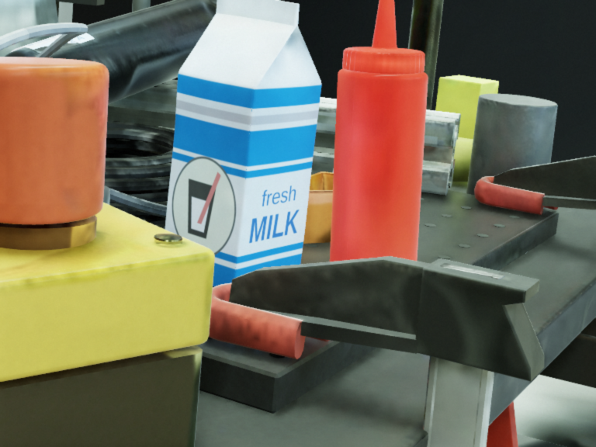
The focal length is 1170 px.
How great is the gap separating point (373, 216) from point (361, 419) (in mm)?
107

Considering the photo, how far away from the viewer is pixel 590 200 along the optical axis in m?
0.581

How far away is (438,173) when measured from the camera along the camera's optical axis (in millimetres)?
617

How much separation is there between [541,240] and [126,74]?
224 millimetres

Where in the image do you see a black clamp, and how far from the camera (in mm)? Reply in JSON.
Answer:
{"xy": [443, 320], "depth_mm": 341}

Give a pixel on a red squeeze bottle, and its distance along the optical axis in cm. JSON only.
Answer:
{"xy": [373, 201], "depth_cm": 44.4}

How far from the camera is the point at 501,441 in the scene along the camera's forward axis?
63.9 cm

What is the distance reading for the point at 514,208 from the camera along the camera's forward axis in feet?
1.957

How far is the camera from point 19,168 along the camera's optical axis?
10.72 inches

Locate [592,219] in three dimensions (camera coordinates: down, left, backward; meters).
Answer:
(-0.002, -0.167, -0.665)

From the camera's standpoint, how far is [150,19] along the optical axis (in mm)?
611

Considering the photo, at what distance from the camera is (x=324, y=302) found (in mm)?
363

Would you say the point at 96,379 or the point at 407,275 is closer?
the point at 96,379

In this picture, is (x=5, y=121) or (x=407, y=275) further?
(x=407, y=275)

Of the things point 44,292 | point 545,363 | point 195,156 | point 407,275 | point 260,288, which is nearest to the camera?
point 44,292

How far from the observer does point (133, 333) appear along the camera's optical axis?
0.938 ft

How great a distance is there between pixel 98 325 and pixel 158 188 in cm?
22.8

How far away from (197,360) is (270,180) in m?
0.130

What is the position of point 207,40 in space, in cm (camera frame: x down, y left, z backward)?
(-6.7, 3.3, -43.2)
